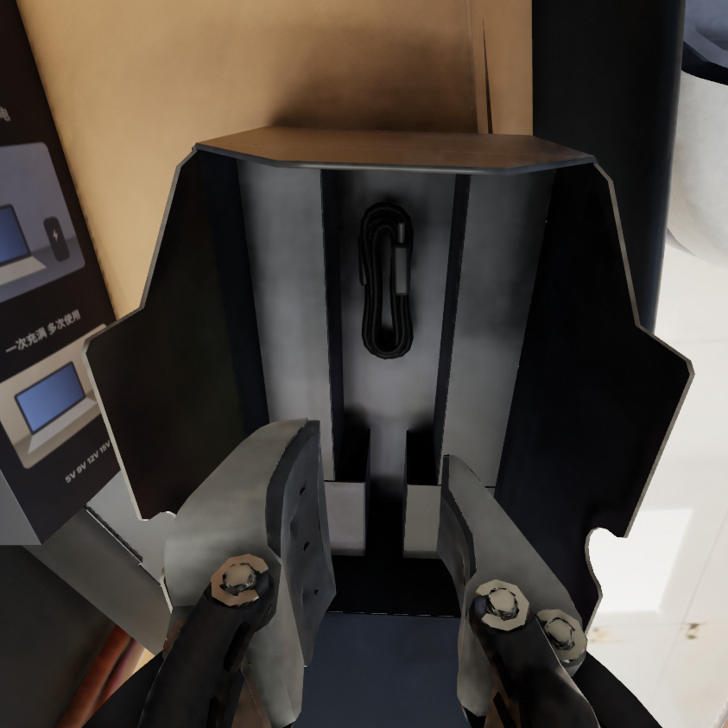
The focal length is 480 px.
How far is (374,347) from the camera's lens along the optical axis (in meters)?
0.20

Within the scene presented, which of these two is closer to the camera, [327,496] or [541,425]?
[541,425]

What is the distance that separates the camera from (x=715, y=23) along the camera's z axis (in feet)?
1.33

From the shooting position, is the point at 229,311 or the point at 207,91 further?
the point at 207,91

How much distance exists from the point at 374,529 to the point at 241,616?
7.15 inches

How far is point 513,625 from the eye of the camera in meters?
0.07

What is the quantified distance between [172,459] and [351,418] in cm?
11.7

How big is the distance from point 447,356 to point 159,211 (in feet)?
0.41

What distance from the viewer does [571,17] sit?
0.24 metres

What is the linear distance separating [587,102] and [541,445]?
0.20 meters

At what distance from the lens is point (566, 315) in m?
0.13

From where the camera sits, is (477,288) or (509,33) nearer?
(477,288)

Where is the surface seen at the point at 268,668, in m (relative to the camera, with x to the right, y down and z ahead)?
(-0.016, 0.052, 0.079)

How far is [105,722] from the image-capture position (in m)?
0.07

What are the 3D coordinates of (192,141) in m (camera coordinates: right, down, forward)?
(-0.061, -0.079, 0.184)

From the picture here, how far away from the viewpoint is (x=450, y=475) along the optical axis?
10.9 centimetres

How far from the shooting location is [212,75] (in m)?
0.17

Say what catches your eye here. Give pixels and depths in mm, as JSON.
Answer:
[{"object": "black coiled cable", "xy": [367, 254], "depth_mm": 186}]
